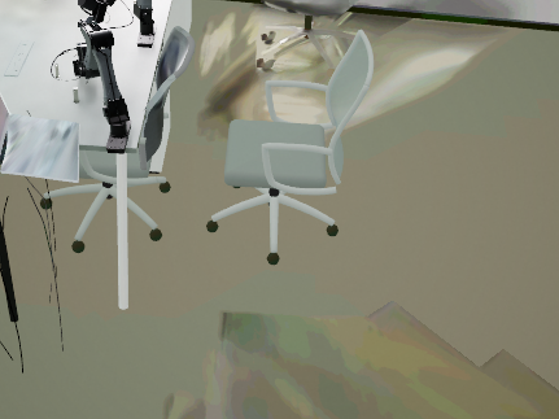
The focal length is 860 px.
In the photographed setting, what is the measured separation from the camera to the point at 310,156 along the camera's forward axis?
386.6cm

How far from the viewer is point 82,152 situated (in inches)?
142.03

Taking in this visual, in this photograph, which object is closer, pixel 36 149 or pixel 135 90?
pixel 36 149

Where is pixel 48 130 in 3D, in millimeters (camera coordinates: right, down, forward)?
(-827, -283, 3099)

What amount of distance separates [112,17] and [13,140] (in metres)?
1.28

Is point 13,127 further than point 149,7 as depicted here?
No

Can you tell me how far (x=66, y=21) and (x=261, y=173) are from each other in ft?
3.95

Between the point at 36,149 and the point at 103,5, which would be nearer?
the point at 36,149

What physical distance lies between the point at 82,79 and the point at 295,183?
3.312ft

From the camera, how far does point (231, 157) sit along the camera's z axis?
12.543 feet

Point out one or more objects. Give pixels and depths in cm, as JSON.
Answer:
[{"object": "chair", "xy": [139, 166], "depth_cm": 373.2}, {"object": "long white strip", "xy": [22, 53], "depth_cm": 379.3}, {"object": "laptop", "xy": [60, 162], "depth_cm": 297.2}]

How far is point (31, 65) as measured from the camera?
373.2 cm

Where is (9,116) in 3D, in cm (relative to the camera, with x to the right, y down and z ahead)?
(-97.1, -33.6, 311.6)

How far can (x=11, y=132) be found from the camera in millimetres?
3048

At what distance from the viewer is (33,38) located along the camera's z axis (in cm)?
390.7

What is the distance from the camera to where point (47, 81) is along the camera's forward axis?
3.65 meters

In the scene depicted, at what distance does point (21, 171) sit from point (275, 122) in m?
1.46

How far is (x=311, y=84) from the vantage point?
12.993 feet
